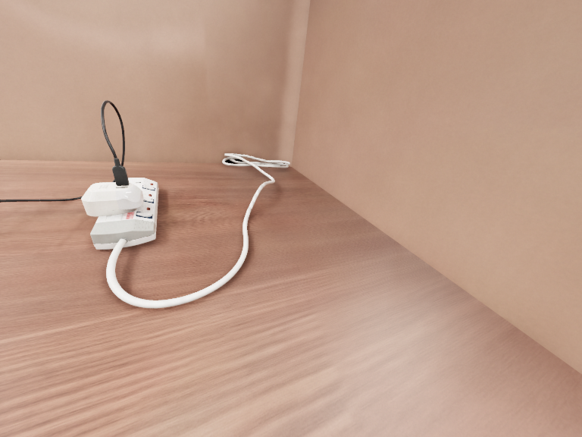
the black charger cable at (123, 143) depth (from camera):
37.7 cm
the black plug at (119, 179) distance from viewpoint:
30.0 cm
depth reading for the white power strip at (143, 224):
29.4 cm
